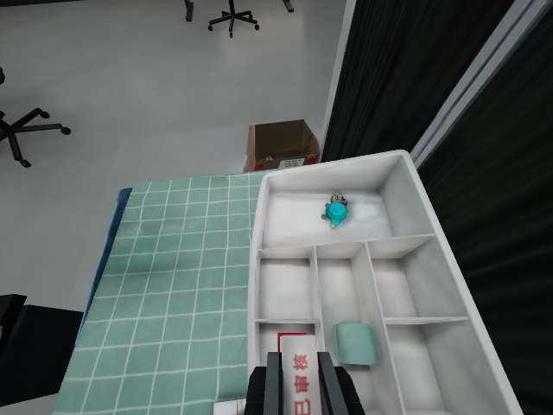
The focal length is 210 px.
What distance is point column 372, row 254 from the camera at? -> ~8.1 in.
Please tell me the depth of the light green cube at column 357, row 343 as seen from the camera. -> ~6.1 in.
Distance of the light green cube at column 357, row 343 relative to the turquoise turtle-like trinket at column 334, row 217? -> ~4.6 in.
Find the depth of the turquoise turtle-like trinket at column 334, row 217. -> ~9.1 in.
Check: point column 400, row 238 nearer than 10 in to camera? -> Yes.
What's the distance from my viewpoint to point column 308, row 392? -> ~3.3 in.
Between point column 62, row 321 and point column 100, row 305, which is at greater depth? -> Point column 62, row 321.
